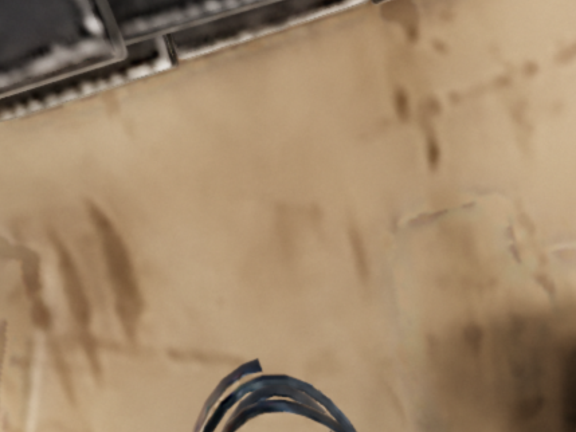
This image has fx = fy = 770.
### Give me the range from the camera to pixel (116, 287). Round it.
Approx. 7 in.

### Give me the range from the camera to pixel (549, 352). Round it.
Approx. 7 in.

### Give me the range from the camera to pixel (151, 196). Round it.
Approx. 7 in.

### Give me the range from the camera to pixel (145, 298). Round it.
Approx. 7 in.

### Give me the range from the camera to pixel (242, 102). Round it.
Approx. 7 in.

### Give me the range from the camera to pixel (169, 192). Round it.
Approx. 7 in.

